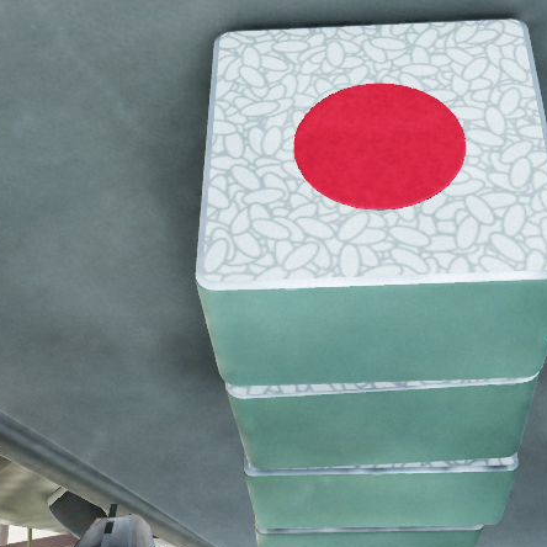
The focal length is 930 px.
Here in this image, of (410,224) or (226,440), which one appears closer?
(410,224)

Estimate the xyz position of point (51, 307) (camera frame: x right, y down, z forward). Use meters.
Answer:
(-0.038, 0.006, 0.162)

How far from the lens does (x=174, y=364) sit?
0.178 metres

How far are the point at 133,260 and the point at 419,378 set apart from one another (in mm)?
63

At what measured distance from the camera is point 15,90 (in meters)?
0.121

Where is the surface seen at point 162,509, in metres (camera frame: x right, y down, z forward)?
(-0.028, 0.060, 0.237)

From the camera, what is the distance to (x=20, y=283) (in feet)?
0.514

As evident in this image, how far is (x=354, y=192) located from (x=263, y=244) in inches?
0.43

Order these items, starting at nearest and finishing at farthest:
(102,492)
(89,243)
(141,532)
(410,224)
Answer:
(410,224) → (141,532) → (89,243) → (102,492)

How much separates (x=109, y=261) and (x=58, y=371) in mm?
39

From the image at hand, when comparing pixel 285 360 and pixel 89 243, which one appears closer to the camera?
pixel 285 360

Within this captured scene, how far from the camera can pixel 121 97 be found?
4.81 inches

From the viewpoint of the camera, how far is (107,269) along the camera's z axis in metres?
0.153

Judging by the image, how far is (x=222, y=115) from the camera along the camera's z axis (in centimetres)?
10.3

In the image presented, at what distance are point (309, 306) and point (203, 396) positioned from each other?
0.100 metres

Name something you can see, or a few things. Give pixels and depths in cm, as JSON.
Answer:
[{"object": "green block", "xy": [426, 270], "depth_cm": 8.9}]

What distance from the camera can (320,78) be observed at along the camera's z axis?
10.5 cm

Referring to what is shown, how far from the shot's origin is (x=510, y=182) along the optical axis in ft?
0.309
